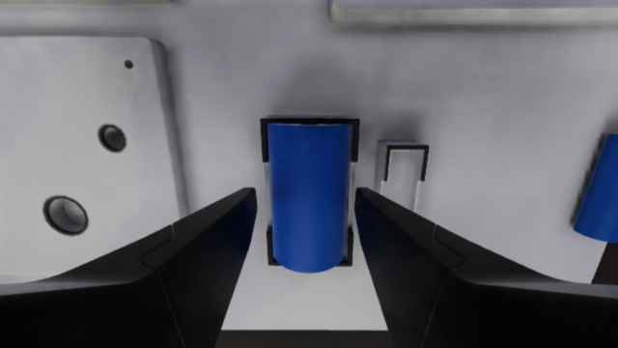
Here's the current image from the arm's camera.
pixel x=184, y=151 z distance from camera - 11cm
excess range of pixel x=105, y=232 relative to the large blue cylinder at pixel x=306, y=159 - 3cm
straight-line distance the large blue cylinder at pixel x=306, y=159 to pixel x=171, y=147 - 7cm
